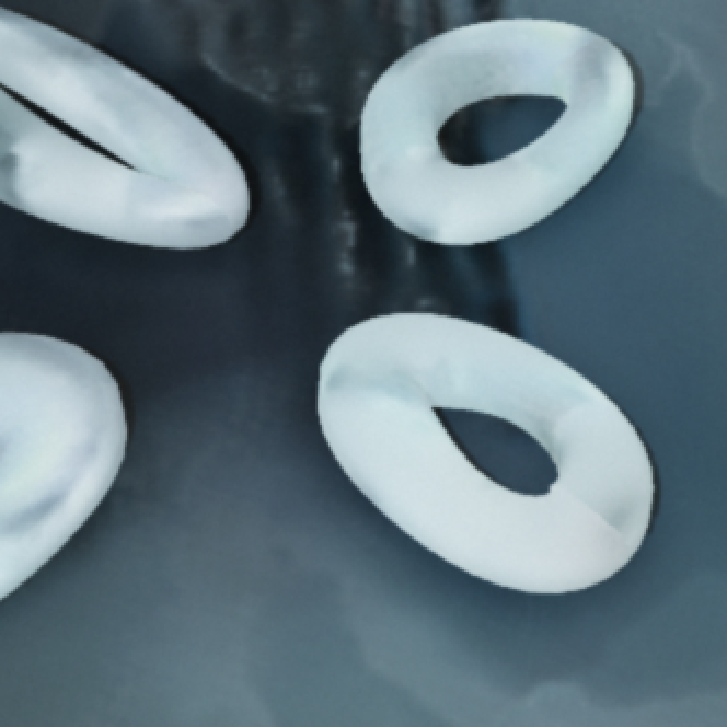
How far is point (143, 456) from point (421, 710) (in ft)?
0.141

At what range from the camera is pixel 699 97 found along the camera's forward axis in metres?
0.548

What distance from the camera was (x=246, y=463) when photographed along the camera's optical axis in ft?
1.687

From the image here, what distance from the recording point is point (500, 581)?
50.3 centimetres

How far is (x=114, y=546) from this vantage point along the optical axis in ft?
1.669

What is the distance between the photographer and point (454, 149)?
544 mm

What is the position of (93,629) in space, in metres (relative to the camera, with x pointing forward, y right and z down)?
(0.504, -0.029, 0.028)

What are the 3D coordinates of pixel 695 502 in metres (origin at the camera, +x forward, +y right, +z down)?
(0.512, 0.035, 0.015)

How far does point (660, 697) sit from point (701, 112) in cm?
7.9

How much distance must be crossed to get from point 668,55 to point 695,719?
0.294ft

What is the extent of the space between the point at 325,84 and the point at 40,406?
62 millimetres

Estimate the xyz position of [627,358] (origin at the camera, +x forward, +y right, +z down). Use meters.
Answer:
(0.523, 0.029, -0.001)

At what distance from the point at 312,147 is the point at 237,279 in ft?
0.073

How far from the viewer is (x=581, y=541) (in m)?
0.502

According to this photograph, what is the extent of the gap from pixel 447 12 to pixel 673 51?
2.7 cm

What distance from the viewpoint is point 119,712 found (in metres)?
0.499

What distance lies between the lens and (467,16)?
0.559 metres

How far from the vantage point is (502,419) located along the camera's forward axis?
1.696 ft
